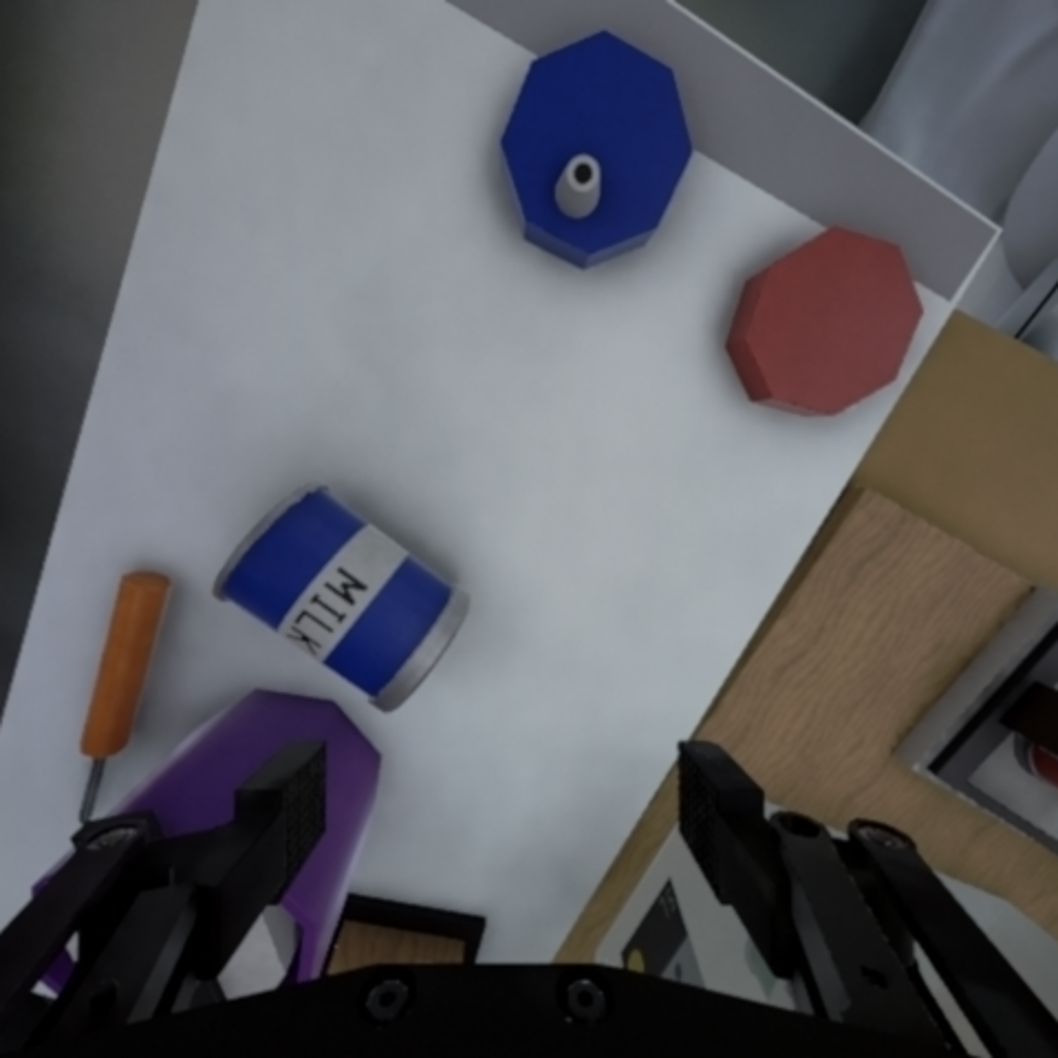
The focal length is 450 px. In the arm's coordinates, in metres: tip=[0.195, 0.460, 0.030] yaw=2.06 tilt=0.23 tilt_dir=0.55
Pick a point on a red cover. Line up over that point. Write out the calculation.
Red cover: at (821, 338)
Spot straight below the gripper: (504, 591)
Gap right in the image ≈ 0.114 m
Gap up in the image ≈ 0.101 m
Image right, in the arm's axes = (cos(yaw), sin(yaw)) = (cos(2.06), sin(2.06)) = (-0.470, 0.883)
Image up, in the arm's axes = (-sin(yaw), cos(yaw)) = (-0.883, -0.470)
Move = gap right × image right + gap up × image up = 0.114 × (-0.470, 0.883) + 0.101 × (-0.883, -0.470) = (-0.143, 0.053) m
Goal = tip + move = (0.195, 0.460) + (-0.143, 0.053) = (0.052, 0.513) m
Length of the move = √((-0.143)² + 0.053²) = 0.153 m
Lined up to begin with (within 0.02 m)? 0.153 ≥ 0.02, so no
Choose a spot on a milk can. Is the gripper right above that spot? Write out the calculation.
Milk can: at (336, 567)
Spot straight below the gripper: (504, 591)
Gap right in the image ≈ -0.054 m
Gap up in the image ≈ 0.026 m
Image right, in the arm's axes = (cos(yaw), sin(yaw)) = (cos(2.06), sin(2.06)) = (-0.470, 0.883)
Image up, in the arm's axes = (-sin(yaw), cos(yaw)) = (-0.883, -0.470)
Move = gap right × image right + gap up × image up = -0.054 × (-0.470, 0.883) + 0.026 × (-0.883, -0.470) = (0.002, -0.060) m
Goal = tip + move = (0.195, 0.460) + (0.002, -0.060) = (0.197, 0.400) m
Length of the move = √(0.002² + (-0.060)²) = 0.060 m
Lined up (within 0.02 m)? 0.060 ≥ 0.02, so no
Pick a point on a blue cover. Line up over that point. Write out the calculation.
Blue cover: at (596, 142)
Spot straight below the gripper: (504, 591)
Gap right in the image ≈ 0.031 m
Gap up in the image ≈ 0.162 m
Image right, in the arm's axes = (cos(yaw), sin(yaw)) = (cos(2.06), sin(2.06)) = (-0.470, 0.883)
Image up, in the arm's axes = (-sin(yaw), cos(yaw)) = (-0.883, -0.470)
Move = gap right × image right + gap up × image up = 0.031 × (-0.470, 0.883) + 0.162 × (-0.883, -0.470) = (-0.158, -0.049) m
Goal = tip + move = (0.195, 0.460) + (-0.158, -0.049) = (0.037, 0.411) m
Length of the move = √((-0.158)² + (-0.049)²) = 0.165 m
Lined up to begin with (within 0.02 m)? 0.165 ≥ 0.02, so no
